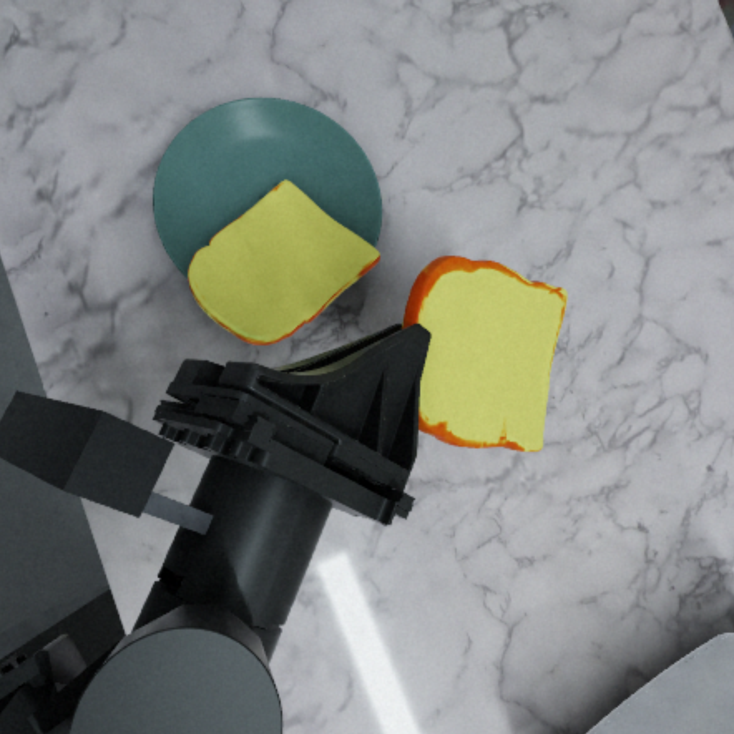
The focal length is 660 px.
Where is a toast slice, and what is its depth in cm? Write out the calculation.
Location: (462, 313)
Edge pixels: (462, 446), (493, 260)
Size in pixels = √((493 - 462)² + (446 - 260)²) = 189 px
Actual size ≈ 10.4 cm
Distance = focal length · actual size / size in pixels = 660 · 10.4 / 189 = 36.3 cm
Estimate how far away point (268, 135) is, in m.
0.552
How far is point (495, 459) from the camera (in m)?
0.558
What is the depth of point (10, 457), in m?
0.229
